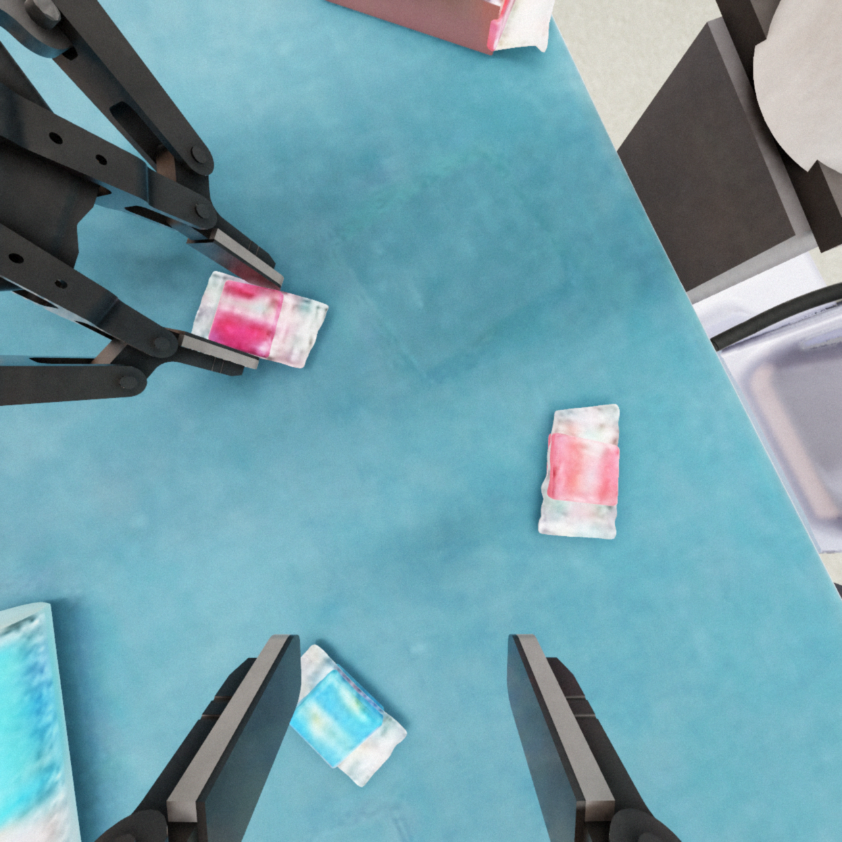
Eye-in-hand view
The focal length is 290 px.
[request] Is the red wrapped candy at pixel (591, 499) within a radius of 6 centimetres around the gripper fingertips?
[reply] Nope
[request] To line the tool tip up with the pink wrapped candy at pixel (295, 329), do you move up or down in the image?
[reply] Up
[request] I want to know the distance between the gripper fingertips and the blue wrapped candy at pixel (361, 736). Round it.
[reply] Roughly 11 centimetres
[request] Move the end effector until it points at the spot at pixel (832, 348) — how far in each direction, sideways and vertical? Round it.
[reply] Right 37 centimetres, up 12 centimetres
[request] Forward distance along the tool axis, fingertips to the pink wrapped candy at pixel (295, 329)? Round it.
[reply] Roughly 9 centimetres
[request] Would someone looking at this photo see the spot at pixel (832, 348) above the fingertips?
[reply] Yep
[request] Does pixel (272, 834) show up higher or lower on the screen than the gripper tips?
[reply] Lower
